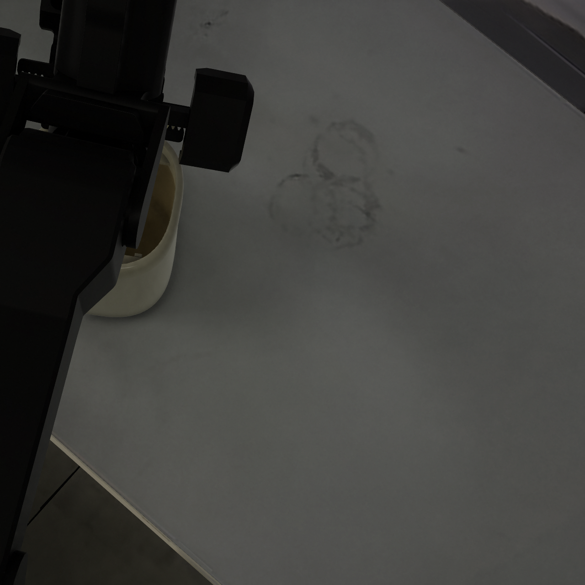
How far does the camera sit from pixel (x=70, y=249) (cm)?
approx. 46.4 cm
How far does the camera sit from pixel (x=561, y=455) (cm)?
approx. 91.4 cm
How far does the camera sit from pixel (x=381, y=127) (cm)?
approx. 99.5 cm
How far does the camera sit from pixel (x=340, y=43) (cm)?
approx. 101.9 cm
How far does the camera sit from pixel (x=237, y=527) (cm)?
approx. 85.6 cm
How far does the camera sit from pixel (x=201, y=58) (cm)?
approx. 99.2 cm
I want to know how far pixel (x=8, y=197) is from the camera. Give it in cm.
approx. 46.5 cm
